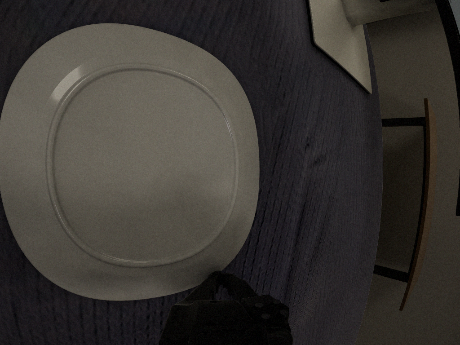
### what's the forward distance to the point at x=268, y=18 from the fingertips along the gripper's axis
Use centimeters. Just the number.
4.8

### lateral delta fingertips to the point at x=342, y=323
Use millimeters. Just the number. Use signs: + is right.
231

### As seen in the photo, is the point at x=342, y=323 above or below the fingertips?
below

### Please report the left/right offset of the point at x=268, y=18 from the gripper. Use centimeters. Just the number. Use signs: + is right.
3.5

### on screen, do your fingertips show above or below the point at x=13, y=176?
below

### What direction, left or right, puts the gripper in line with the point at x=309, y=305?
right

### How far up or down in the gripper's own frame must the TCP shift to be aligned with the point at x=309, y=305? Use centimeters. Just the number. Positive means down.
11.6

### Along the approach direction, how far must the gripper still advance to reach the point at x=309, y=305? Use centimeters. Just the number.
9.3

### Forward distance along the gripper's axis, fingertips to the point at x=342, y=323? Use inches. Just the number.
7.0

